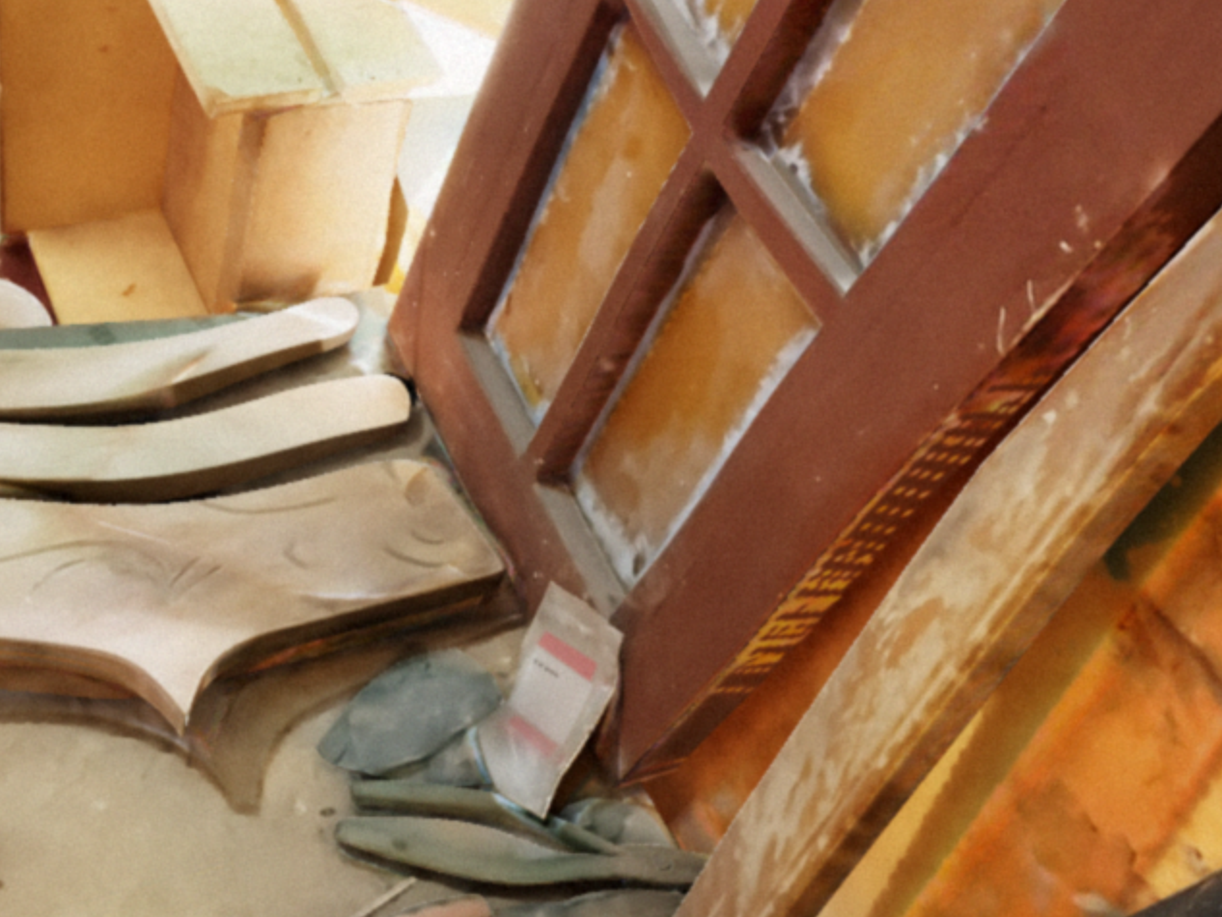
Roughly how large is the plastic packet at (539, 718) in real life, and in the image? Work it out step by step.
Real span ~ 11.4 cm
Edge pixels: (500, 794), (595, 612)
Apparent span = sqrt((595 - 500)**2 + (794 - 612)**2) = 205 px
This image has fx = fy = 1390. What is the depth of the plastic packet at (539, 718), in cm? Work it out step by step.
Distance from the camera = focal length * real span / apparent span = 1390 * 11.4 / 205 = 77.3 cm
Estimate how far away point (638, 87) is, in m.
0.694
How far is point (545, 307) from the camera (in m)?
0.805
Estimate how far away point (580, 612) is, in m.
0.788
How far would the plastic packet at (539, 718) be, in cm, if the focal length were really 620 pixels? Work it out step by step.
Distance from the camera = focal length * real span / apparent span = 620 * 11.4 / 205 = 34.5 cm
